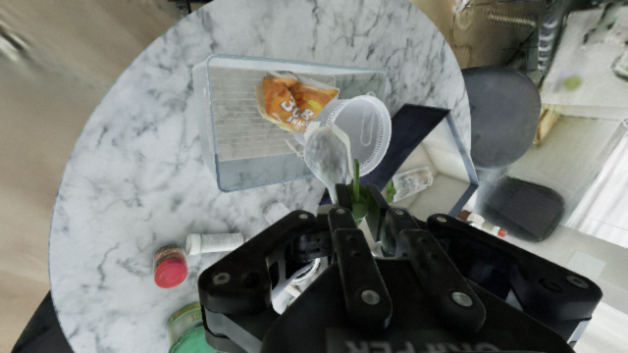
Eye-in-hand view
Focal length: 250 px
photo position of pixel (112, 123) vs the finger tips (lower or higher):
Higher.
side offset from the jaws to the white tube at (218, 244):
Left by 18.5cm.
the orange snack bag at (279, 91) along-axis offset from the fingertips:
21.5cm.
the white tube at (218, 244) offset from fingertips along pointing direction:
20.1cm.
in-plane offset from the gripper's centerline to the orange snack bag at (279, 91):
Left by 7.3cm and up by 6.0cm.
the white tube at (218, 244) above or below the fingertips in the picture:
Below.
